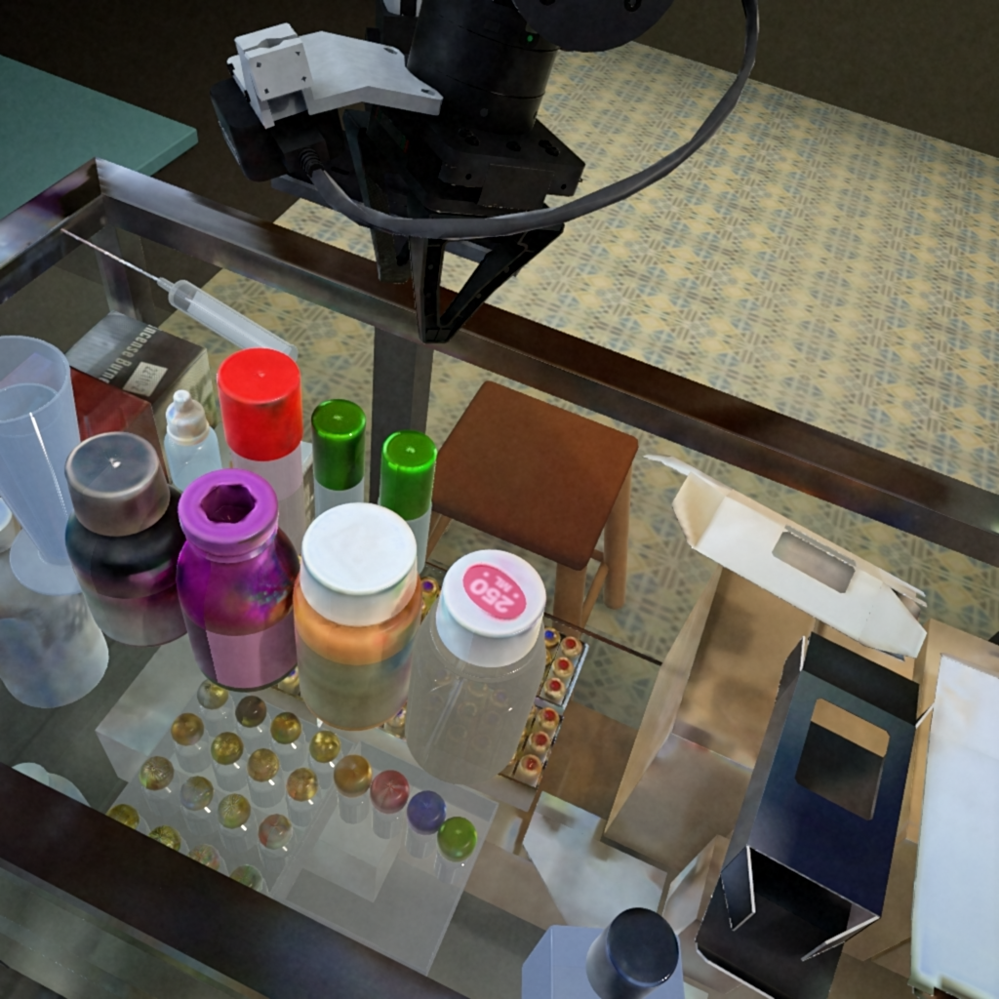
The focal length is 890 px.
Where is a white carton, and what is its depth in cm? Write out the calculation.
Position in the image: (723, 525)
Edges: (676, 496), (925, 637)
Span in pixels = sqrt((925 - 676)^2 + (637 - 496)^2) = 286 px
Physical span: about 15.0 cm
Distance from the camera = focal length * physical span / span in pixels = 890 * 15.0 / 286 = 46.7 cm
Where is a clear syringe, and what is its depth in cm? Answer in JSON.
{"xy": [185, 299], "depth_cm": 57.3}
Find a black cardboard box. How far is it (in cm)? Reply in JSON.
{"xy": [853, 720], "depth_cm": 42.2}
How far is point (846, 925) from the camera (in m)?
0.389
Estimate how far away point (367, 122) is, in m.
0.396
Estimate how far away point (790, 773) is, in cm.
39.8
